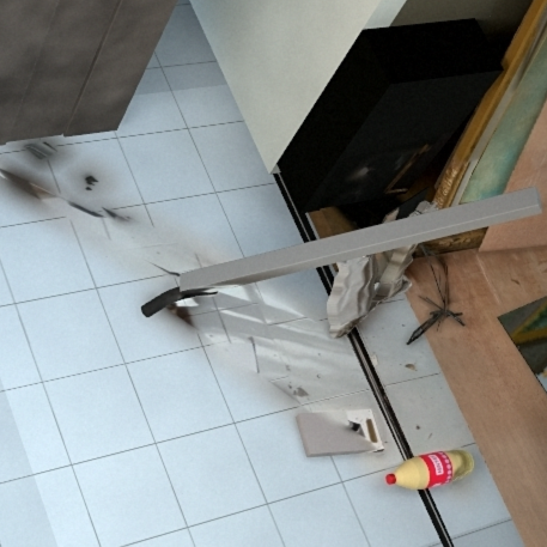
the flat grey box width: 0.14 m
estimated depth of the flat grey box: 4.39 m
